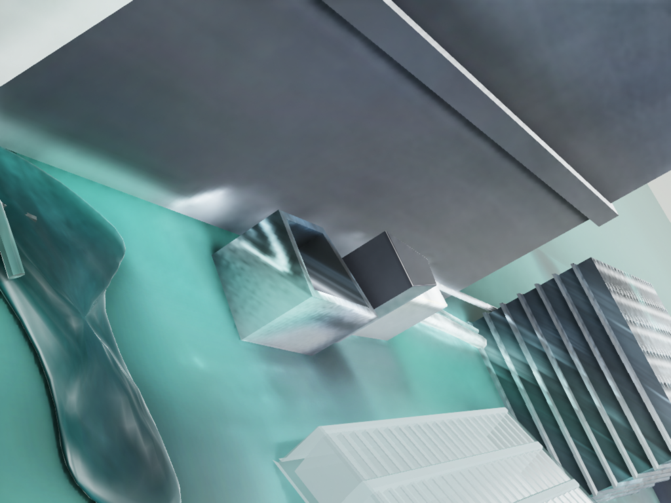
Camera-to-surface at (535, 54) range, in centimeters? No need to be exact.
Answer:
48
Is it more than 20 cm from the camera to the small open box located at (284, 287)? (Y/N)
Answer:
Y.
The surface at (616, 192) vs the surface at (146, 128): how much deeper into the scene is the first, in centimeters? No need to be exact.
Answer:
26
